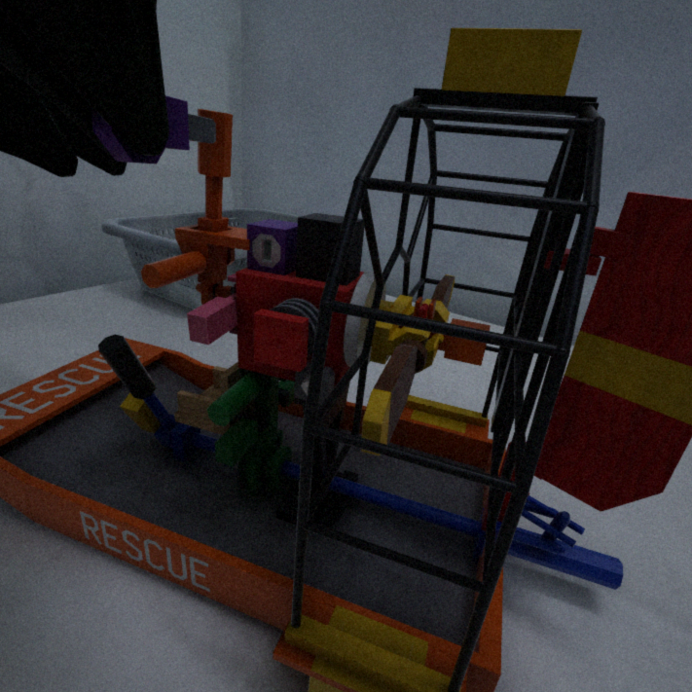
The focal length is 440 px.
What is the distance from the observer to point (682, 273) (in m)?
0.176

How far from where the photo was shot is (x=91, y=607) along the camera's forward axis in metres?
0.235

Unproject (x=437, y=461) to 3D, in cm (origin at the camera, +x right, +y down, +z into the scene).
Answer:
(2.9, 3.6, 13.8)

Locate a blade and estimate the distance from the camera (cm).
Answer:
(396,380), 16.7 cm

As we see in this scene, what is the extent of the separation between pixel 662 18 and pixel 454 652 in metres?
0.737

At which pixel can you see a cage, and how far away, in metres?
(533, 73), 0.180 metres

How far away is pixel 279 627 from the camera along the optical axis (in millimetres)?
232

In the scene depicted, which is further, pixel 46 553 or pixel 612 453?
pixel 46 553

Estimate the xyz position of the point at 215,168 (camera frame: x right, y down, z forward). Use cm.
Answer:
(-7.2, -9.7, 24.1)

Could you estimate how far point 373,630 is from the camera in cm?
20.3

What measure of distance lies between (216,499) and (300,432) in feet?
0.326

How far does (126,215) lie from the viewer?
2.733 ft

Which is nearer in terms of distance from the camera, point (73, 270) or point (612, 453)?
point (612, 453)

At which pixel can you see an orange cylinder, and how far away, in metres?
[194, 265], 0.245 metres

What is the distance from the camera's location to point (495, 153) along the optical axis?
2.319 feet

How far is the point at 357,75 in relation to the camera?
0.801 meters

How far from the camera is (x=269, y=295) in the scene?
0.241 metres

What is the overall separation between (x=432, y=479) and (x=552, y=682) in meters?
0.142

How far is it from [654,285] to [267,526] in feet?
0.823

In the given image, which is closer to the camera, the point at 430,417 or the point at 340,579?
the point at 340,579
